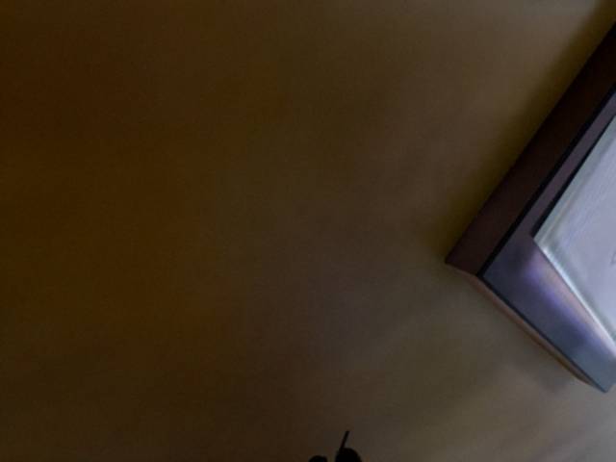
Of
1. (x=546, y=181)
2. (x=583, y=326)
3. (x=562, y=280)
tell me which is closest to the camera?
(x=546, y=181)

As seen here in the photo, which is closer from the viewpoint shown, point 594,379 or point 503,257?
point 503,257

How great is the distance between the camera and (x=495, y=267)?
120mm

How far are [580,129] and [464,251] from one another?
0.043m

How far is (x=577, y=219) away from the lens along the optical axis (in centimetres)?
13.6

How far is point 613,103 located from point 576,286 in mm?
64

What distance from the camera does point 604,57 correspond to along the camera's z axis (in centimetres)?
12.3

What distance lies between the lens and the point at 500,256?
0.392ft

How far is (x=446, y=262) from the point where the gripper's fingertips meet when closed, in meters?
0.061

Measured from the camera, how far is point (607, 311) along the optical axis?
0.182m

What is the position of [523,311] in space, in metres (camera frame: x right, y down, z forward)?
(0.065, 0.024, 0.138)

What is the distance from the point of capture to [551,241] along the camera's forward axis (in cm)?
13.3

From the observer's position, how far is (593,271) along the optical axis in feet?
0.520

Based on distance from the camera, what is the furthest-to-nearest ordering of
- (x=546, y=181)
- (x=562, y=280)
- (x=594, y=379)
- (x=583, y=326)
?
(x=594, y=379), (x=583, y=326), (x=562, y=280), (x=546, y=181)

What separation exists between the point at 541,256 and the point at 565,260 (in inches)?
0.71

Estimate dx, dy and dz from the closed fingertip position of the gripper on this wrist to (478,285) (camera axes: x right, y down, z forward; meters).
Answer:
(0.043, -0.035, 0.033)

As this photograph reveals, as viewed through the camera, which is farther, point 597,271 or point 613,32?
point 597,271

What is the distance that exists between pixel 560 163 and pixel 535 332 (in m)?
0.064

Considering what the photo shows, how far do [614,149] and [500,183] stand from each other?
3.6cm

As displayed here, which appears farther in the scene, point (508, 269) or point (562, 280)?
point (562, 280)

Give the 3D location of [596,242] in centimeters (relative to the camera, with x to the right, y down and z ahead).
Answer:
(9.4, 0.4, 15.0)

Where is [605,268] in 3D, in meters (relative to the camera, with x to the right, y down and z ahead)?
(0.106, 0.013, 0.163)

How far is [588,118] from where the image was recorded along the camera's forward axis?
0.388ft

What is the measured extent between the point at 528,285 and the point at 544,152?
39 millimetres

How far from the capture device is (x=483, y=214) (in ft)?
0.412
